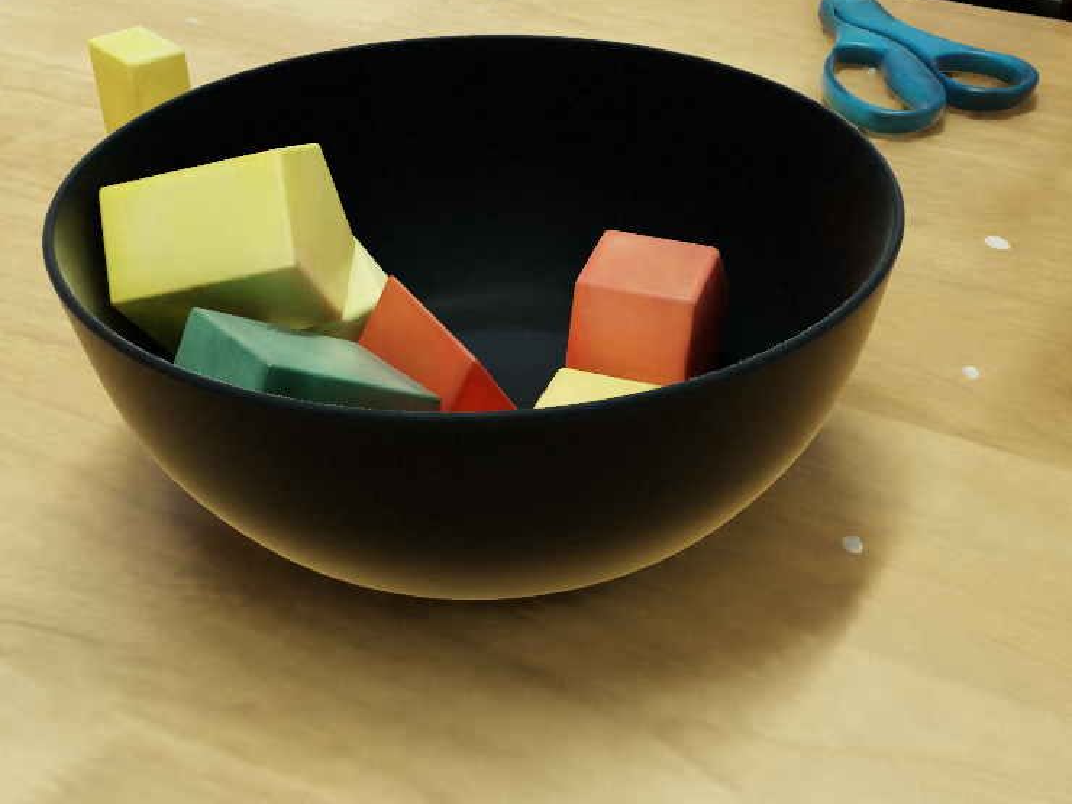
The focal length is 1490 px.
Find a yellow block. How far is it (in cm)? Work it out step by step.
Position in the image: (196, 255)
Opposite edges: (107, 273), (349, 227)
Apparent size = sqrt((349 - 107)**2 + (273 - 227)**2) = 246 px
True size ~ 5.2 cm
Distance = focal length * true size / apparent size = 1490 * 5.2 / 246 = 31.5 cm
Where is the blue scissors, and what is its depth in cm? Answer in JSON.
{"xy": [864, 16], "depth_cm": 56.0}
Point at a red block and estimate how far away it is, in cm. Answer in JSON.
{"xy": [678, 307], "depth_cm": 32.2}
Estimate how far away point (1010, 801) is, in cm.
25.7
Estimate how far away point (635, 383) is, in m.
0.325
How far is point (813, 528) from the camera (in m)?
0.319
